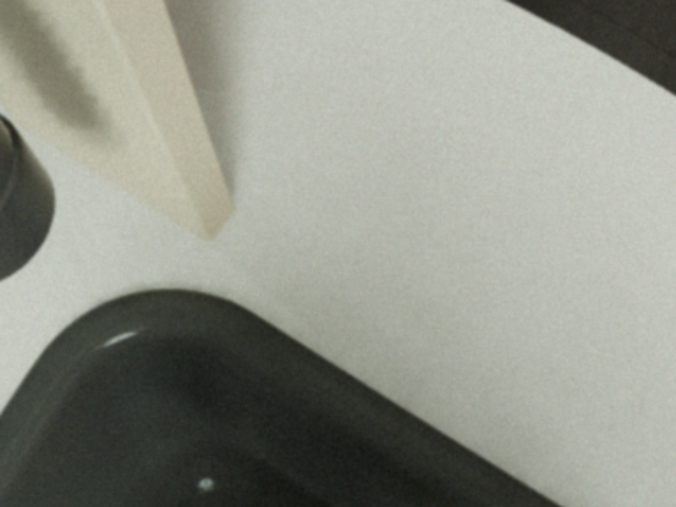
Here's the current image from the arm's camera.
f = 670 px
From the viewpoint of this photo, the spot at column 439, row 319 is 0.14 meters away.
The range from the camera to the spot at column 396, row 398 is 0.14 meters.
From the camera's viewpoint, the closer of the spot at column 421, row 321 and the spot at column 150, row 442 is the spot at column 421, row 321.
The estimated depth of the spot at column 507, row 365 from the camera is 0.14 meters.
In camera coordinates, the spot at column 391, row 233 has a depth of 0.15 meters.
